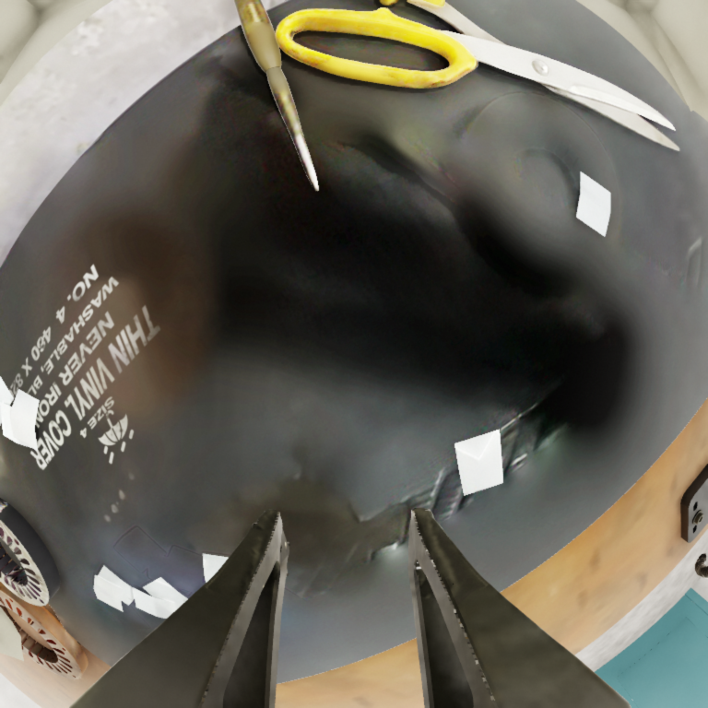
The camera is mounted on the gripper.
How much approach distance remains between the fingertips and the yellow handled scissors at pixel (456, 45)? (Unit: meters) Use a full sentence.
The forward offset of the yellow handled scissors at pixel (456, 45) from the gripper's fingertips along the gripper's axis is 0.101 m.
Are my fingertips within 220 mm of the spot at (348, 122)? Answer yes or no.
Yes
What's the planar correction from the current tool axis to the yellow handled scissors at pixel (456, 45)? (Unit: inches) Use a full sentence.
It's 2.0 in right and 6.4 in up in the gripper's frame.
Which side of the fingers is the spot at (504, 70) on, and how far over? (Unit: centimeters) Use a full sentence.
The off-center distance of the spot at (504, 70) from the gripper centerline is 8.1 cm right.
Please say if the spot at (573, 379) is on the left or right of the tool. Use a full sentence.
From the hand's current position, the spot at (573, 379) is to the right.
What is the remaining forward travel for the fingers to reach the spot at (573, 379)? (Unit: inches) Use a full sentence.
The along-axis distance from the fingertips to the spot at (573, 379) works out to 2.6 in.
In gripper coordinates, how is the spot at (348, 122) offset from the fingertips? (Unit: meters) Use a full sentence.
Move the gripper 0.002 m right, 0.118 m up and 0.096 m forward.
